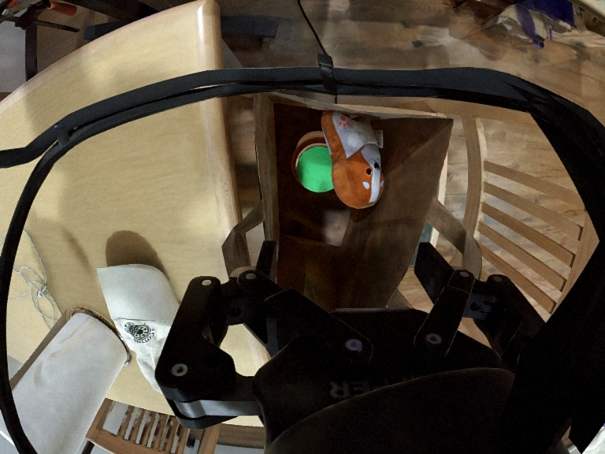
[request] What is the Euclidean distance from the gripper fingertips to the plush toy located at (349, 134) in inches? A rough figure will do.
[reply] About 8 in.
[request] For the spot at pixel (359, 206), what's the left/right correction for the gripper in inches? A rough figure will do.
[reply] Right by 2 in.
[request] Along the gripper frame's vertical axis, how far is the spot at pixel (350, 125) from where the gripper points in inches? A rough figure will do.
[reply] Up by 3 in.
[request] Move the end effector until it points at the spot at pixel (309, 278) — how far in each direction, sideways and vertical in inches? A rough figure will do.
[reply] Left by 1 in / down by 5 in.
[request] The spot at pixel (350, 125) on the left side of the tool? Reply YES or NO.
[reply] NO.
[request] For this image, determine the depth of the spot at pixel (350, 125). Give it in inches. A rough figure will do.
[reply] About 13 in.
